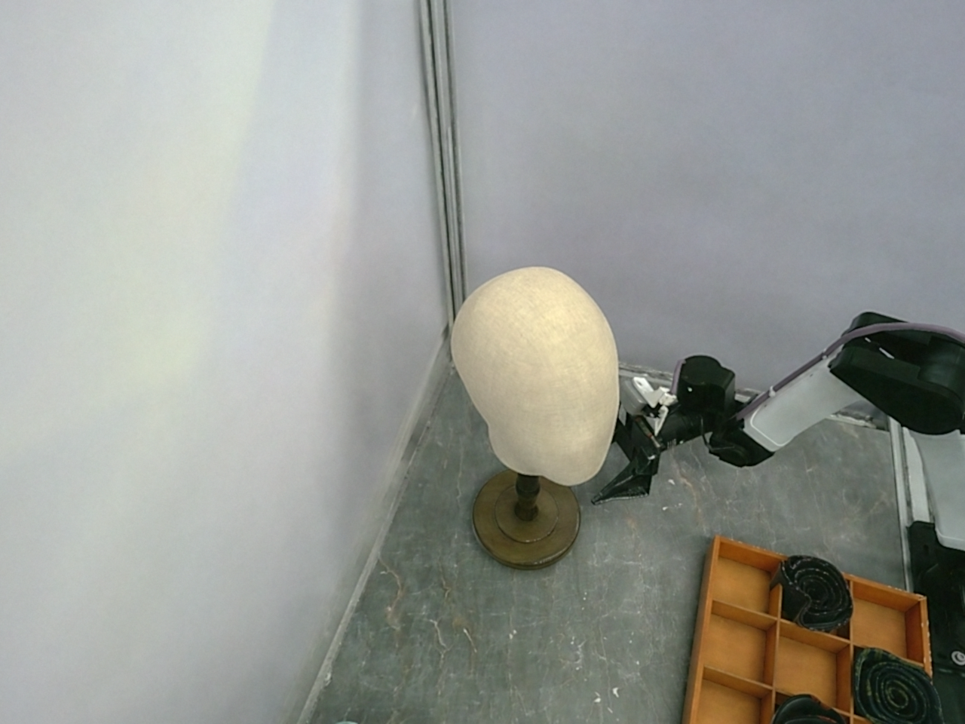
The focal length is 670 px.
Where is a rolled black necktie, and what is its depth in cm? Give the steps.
Pixel: (830, 595)
Opposite edges: (784, 611), (842, 574)
Size in the image = √((842 − 784)² + (611 − 574)²) = 69 px
Real size ≈ 8.9 cm
Distance from the camera = focal length × real size / size in the image = 670 × 8.9 / 69 = 86.4 cm
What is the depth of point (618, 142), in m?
0.909
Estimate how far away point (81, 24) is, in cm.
36.7
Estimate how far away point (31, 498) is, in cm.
40.6
